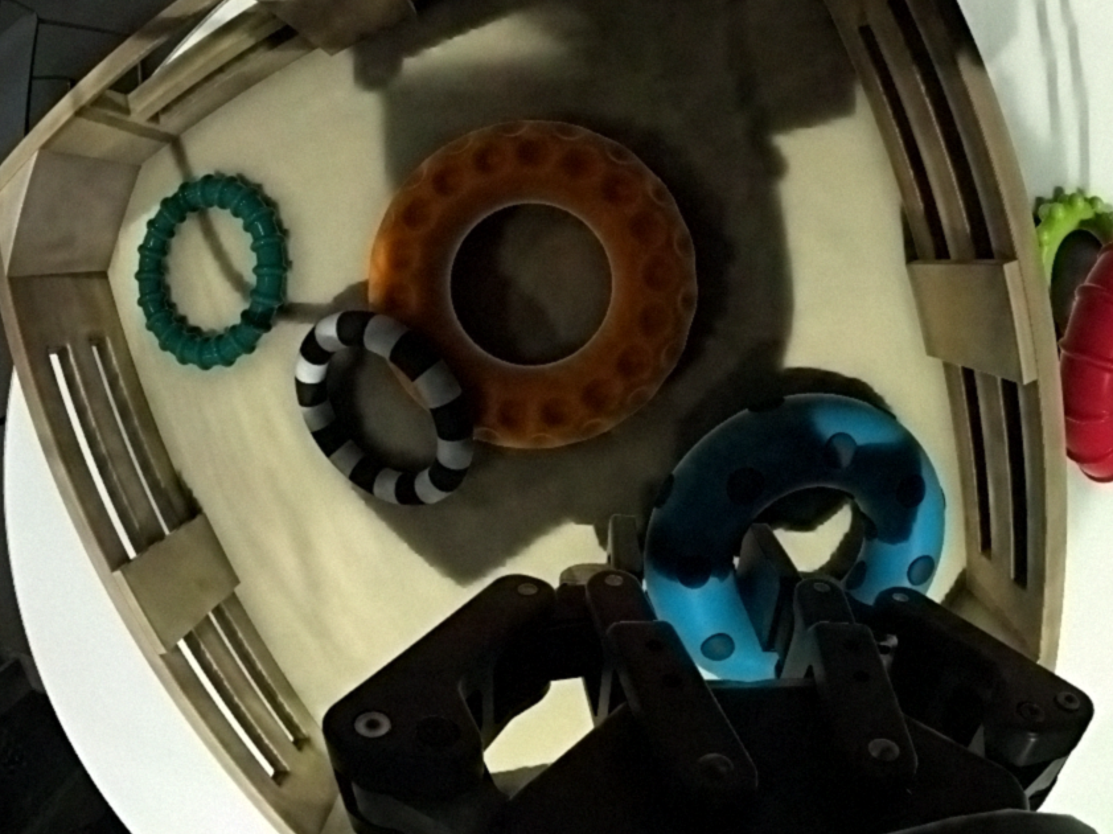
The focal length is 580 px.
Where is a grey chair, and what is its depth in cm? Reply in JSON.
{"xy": [5, 99], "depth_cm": 70.8}
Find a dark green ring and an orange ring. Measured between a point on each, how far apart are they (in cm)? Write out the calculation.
Dark green ring: at (272, 284), depth ~ 15.4 cm
Orange ring: at (464, 171), depth ~ 13.4 cm
Gap across the image ~ 6.7 cm
Depth gap = 15.4 - 13.4 = 2.0 cm
Distance = sqrt(gap across the image**2 + depth gap**2) = sqrt(6.7**2 + 2.0**2) = 7.0 cm
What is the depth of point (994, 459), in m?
0.144
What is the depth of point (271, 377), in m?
0.170
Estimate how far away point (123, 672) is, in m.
0.210
